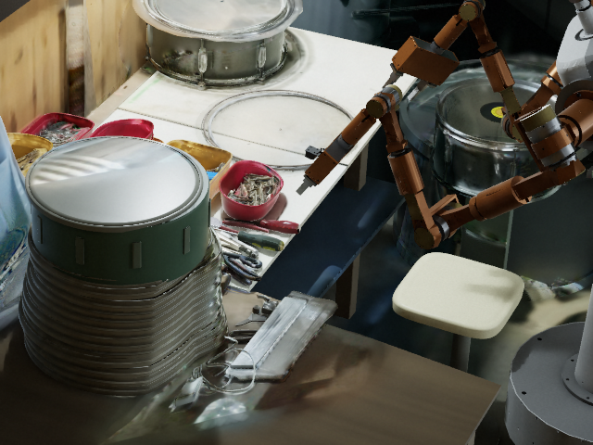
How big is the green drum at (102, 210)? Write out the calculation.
Actual size: about 37.3 cm
Edges: (30, 210), (211, 210)
Size in pixels = 211 - 30 = 181 px
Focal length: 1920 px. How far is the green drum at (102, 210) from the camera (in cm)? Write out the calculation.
Depth = focal length * actual size / size in pixels = 1920 * 37.3 / 181 = 395.7 cm
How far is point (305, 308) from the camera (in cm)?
432.6
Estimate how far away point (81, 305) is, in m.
3.969
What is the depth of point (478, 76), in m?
6.160
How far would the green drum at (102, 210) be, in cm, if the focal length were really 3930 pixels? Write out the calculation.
Depth = focal length * actual size / size in pixels = 3930 * 37.3 / 181 = 809.9 cm
